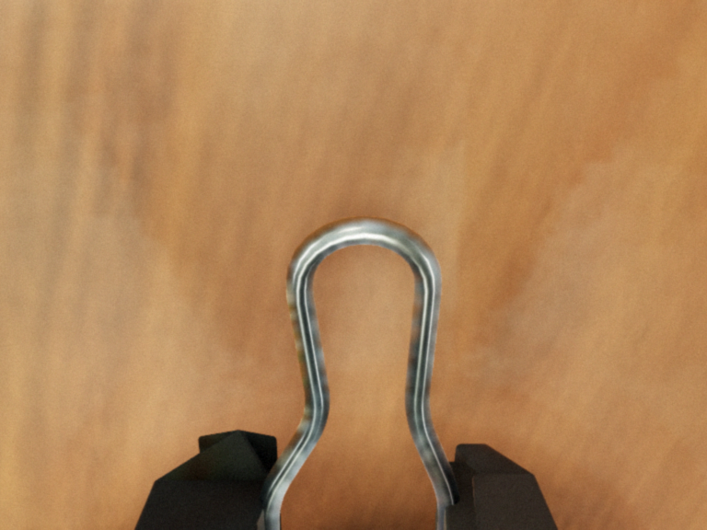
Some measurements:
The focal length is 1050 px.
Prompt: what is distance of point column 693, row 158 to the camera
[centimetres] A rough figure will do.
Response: Roughly 11 centimetres.

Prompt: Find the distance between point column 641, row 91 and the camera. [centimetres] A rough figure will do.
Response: 11 centimetres.

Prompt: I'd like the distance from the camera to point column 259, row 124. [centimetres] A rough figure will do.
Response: It's about 11 centimetres away.

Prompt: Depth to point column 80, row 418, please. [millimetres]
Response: I'd say 137 millimetres.

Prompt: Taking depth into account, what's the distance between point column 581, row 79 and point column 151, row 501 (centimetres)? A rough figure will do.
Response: Approximately 6 centimetres.

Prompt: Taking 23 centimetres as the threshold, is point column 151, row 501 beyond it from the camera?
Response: No.

